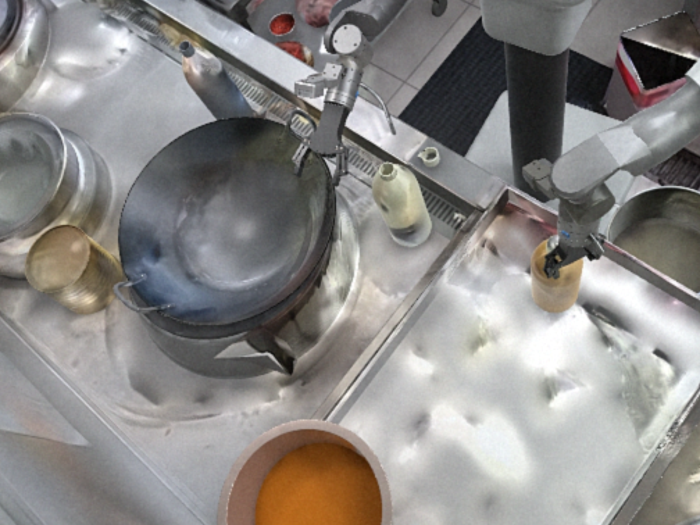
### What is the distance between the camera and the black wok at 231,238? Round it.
Roughly 1.5 m from the viewpoint.

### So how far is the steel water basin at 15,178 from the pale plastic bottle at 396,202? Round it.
1.0 m

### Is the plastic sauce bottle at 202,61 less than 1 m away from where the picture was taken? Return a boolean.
False

